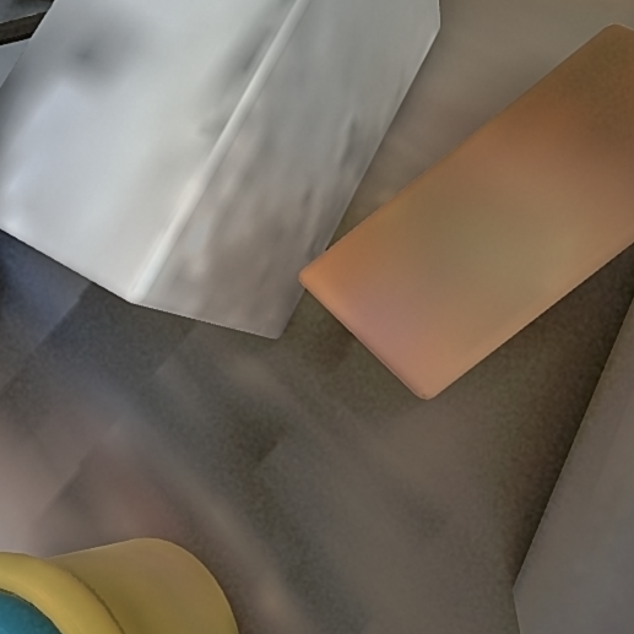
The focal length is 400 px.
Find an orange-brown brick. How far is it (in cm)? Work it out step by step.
Position in the image: (518, 179)
Edges: (485, 122), (601, 267)
Span in pixels = √((601 − 485)² + (267 − 122)²) = 186 px
Physical span ≈ 3.7 cm
Distance from the camera = focal length × physical span ÷ span in pixels = 400 × 3.7 ÷ 186 = 8.0 cm
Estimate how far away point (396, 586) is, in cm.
10.0
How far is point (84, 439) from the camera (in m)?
0.134
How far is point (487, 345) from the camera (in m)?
0.072
